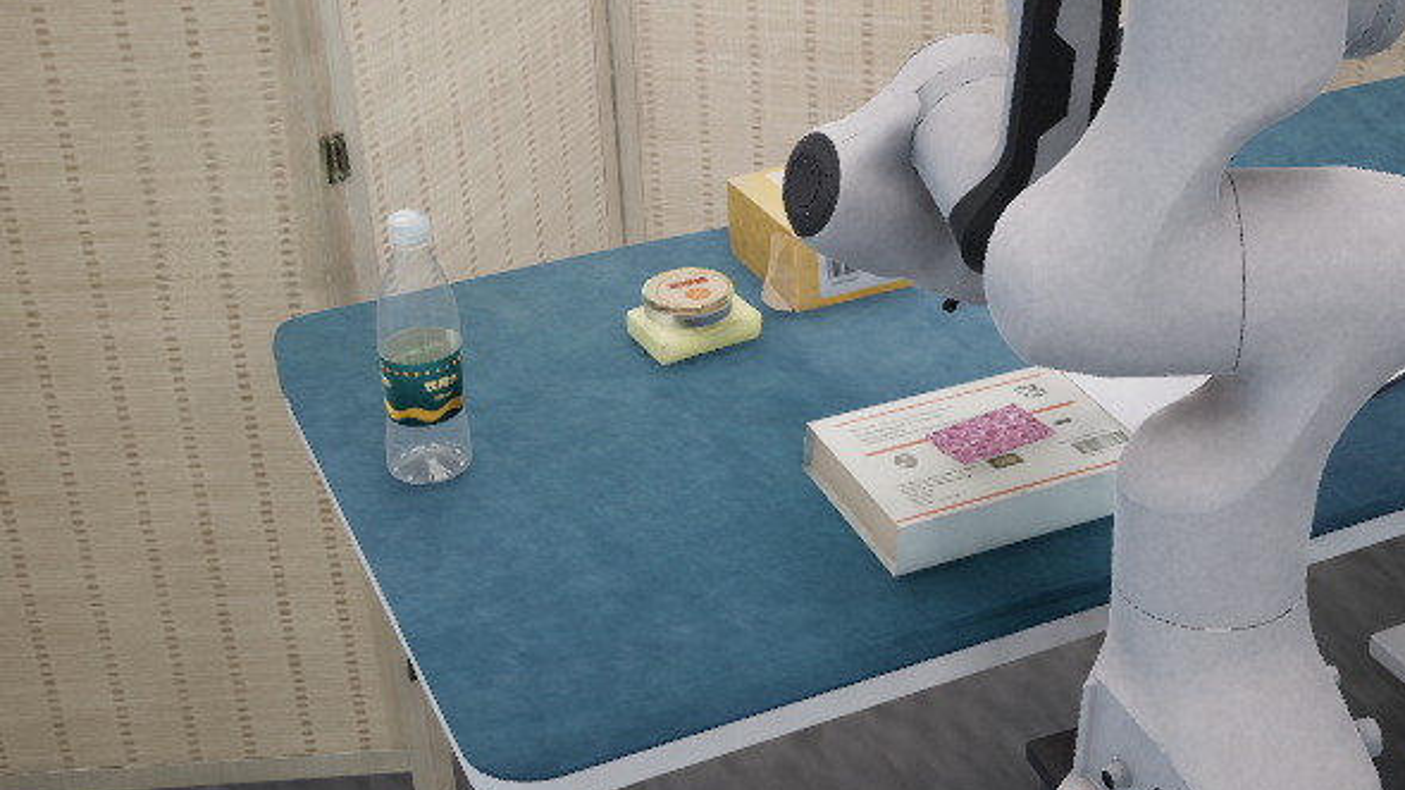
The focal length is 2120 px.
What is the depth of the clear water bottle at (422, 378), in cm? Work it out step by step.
Real span: about 18.4 cm
Opposite edges: (411, 246), (431, 481)
Apparent span = sqrt((431 - 411)^2 + (481 - 246)^2) = 236 px
Distance = focal length * real span / apparent span = 2120 * 18.4 / 236 = 165.3 cm
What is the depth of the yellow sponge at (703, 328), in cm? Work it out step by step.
Real span: about 10.7 cm
Opposite edges: (634, 337), (760, 321)
Apparent span = sqrt((760 - 634)^2 + (337 - 321)^2) = 127 px
Distance = focal length * real span / apparent span = 2120 * 10.7 / 127 = 178.6 cm
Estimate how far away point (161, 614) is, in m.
2.216
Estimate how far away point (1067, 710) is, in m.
2.495
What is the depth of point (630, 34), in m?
2.440
